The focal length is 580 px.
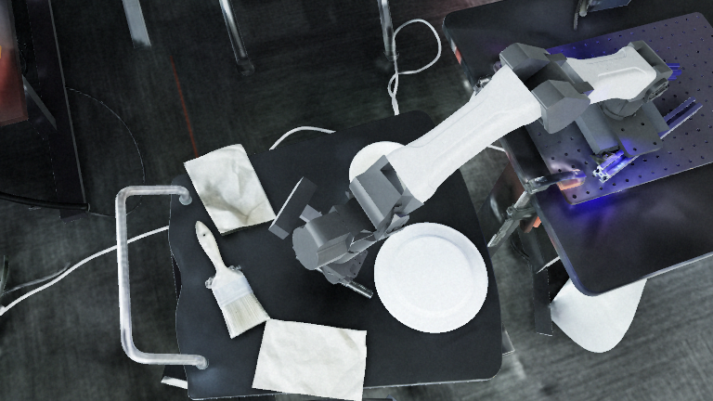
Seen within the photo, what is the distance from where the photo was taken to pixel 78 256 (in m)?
1.668

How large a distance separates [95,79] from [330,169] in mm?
1246

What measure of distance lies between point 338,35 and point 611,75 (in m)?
1.413

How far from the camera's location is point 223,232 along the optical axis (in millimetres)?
964

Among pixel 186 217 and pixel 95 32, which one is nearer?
pixel 186 217

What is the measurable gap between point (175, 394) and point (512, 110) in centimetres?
124.2

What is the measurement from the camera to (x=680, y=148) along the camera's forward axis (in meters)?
1.016

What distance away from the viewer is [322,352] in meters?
0.911

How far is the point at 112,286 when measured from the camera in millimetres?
1638

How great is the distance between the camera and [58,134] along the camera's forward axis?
179.9 centimetres

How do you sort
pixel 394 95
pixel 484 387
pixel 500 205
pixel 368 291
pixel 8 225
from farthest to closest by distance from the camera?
pixel 394 95
pixel 8 225
pixel 484 387
pixel 500 205
pixel 368 291

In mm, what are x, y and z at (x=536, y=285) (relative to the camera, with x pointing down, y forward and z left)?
(248, 1696, -524)

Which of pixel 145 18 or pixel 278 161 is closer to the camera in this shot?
pixel 278 161

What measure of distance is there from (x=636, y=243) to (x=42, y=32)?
1930 millimetres

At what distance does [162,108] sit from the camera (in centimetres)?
189.9

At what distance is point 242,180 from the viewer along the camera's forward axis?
40.33 inches

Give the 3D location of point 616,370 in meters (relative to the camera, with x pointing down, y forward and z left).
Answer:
(0.478, 1.631, -0.731)
